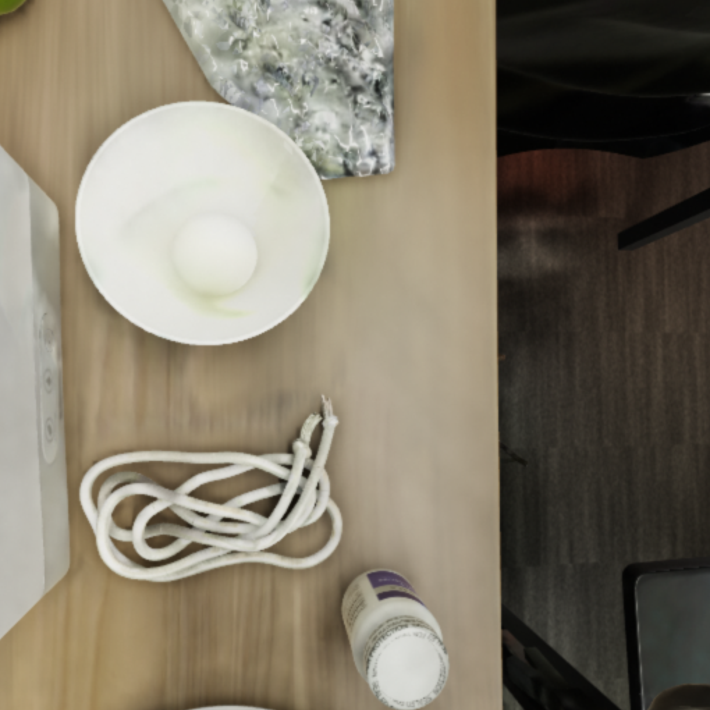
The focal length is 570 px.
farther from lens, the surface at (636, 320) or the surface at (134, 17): the surface at (636, 320)
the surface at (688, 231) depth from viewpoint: 156.1 cm
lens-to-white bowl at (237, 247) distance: 34.0 cm
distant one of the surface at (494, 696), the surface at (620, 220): the surface at (620, 220)
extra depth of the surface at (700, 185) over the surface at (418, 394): 122.5 cm
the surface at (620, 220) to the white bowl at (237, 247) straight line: 145.9 cm
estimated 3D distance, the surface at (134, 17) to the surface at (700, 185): 165.6 cm
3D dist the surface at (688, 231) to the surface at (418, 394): 153.3 cm
